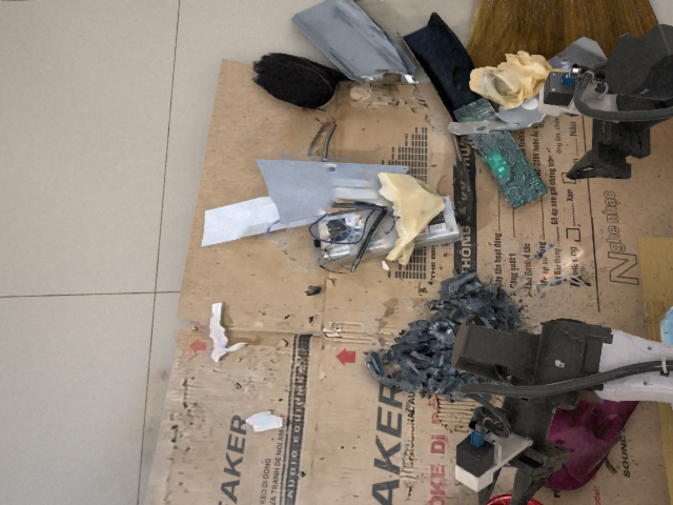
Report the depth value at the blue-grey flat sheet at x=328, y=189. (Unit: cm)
approximately 93.6 centimetres
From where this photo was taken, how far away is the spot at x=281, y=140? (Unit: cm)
approximately 104.0 centimetres
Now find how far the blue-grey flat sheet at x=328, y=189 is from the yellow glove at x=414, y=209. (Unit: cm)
approximately 14.0 centimetres
